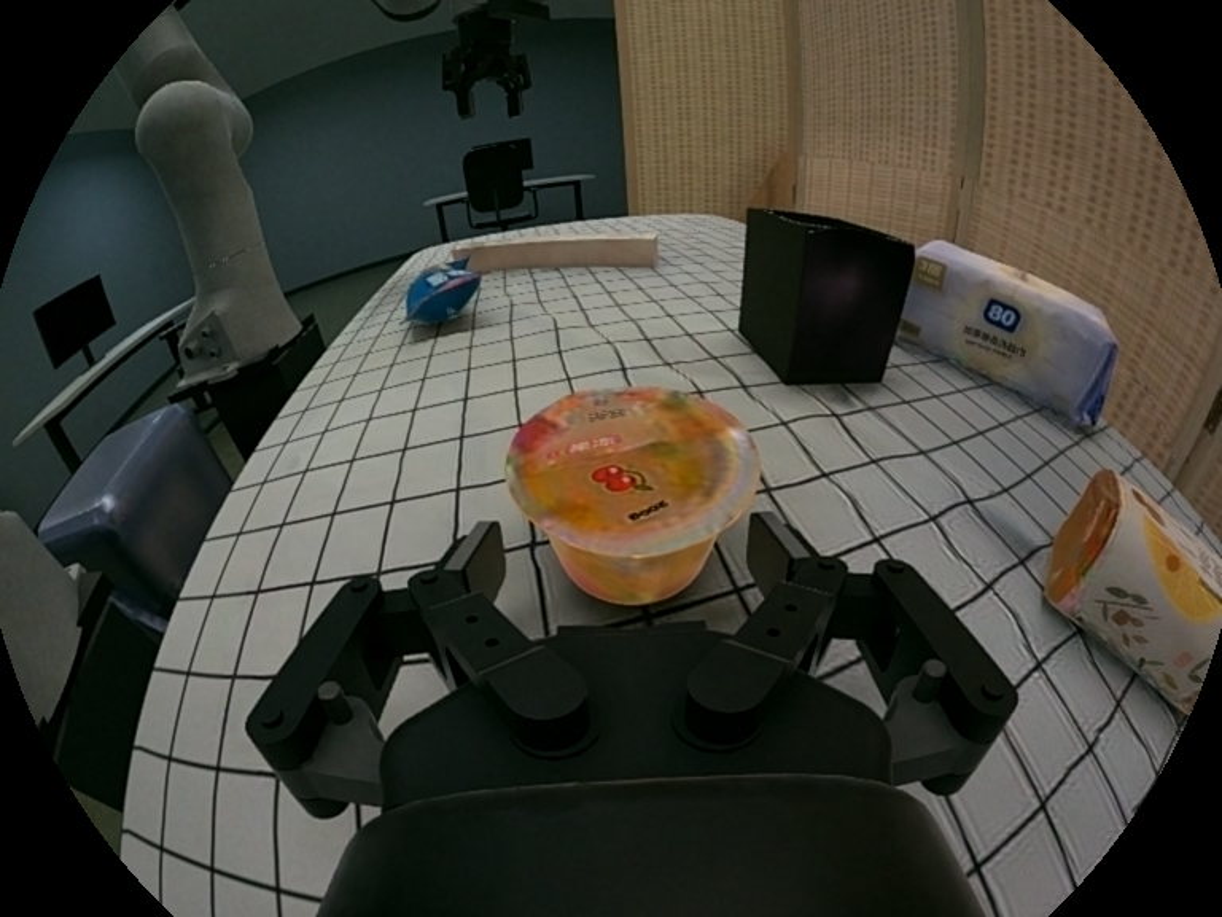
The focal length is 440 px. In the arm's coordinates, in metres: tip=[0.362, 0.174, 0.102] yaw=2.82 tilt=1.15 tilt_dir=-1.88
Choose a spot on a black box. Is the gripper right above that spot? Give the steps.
Black box: at (805, 303)
Where the gripper would land: (628, 580)
Offset right in the picture ≈ 0.119 m
Offset up in the picture ≈ 0.144 m
Picture right, in the arm's axes = (cos(yaw), sin(yaw)) = (cos(2.82), sin(2.82)) = (-0.949, 0.316)
Picture up, in the arm's axes = (-sin(yaw), cos(yaw)) = (-0.316, -0.949)
Move = offset right * picture right + offset up * picture up = 0.119 * (-0.949, 0.316) + 0.144 * (-0.316, -0.949) = (-0.158, -0.099) m
Goal = tip + move = (0.362, 0.174) + (-0.158, -0.099) = (0.204, 0.075) m
Length of the move = sqrt((-0.158)^2 + (-0.099)^2) = 0.186 m
Lined up (within 0.02 m)? 0.186 >= 0.02, so no
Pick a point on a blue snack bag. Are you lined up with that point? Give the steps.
Blue snack bag: at (446, 284)
Where the gripper would land: (628, 580)
Offset right in the picture ≈ -0.164 m
Offset up in the picture ≈ 0.308 m
Picture right, in the arm's axes = (cos(yaw), sin(yaw)) = (cos(2.82), sin(2.82)) = (-0.949, 0.316)
Picture up, in the arm's axes = (-sin(yaw), cos(yaw)) = (-0.316, -0.949)
Move = offset right * picture right + offset up * picture up = -0.164 * (-0.949, 0.316) + 0.308 * (-0.316, -0.949) = (0.058, -0.344) m
Goal = tip + move = (0.362, 0.174) + (0.058, -0.344) = (0.420, -0.170) m
Length of the move = sqrt(0.058^2 + (-0.344)^2) = 0.349 m
Lined up (within 0.02 m)? 0.349 >= 0.02, so no
